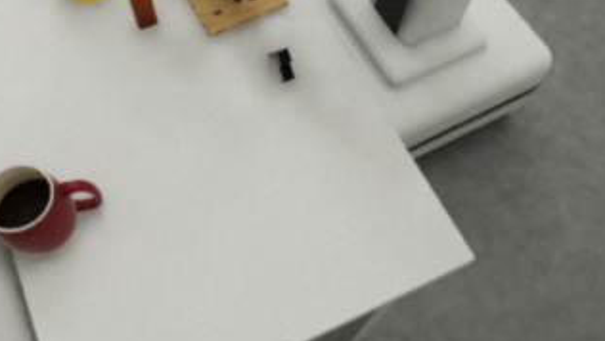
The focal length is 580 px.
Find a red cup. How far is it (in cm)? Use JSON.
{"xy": [37, 223], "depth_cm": 60.7}
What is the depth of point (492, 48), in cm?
135.6
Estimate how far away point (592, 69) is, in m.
1.70
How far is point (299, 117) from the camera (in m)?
0.76
